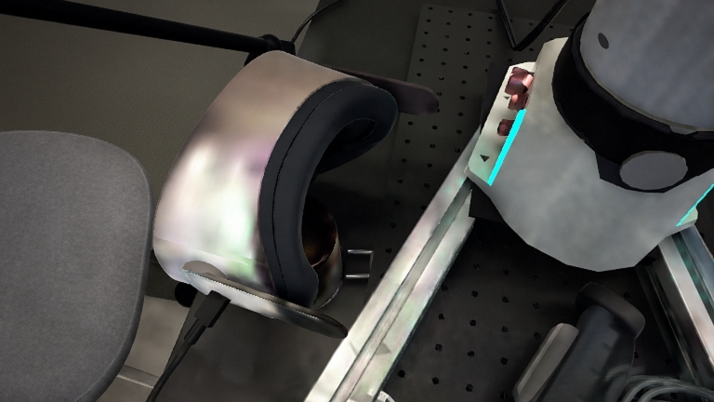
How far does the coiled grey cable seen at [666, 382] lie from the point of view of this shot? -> About 12.9in.
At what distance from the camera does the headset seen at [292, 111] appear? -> About 11.7in.
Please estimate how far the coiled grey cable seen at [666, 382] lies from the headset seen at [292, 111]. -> About 12.0in.
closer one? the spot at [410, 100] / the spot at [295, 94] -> The spot at [295, 94].
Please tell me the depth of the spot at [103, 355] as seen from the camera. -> About 24.2in.
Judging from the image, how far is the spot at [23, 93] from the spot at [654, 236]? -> About 65.4in.
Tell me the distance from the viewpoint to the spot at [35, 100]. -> About 56.5in.
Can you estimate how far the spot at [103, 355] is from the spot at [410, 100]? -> About 20.3in.
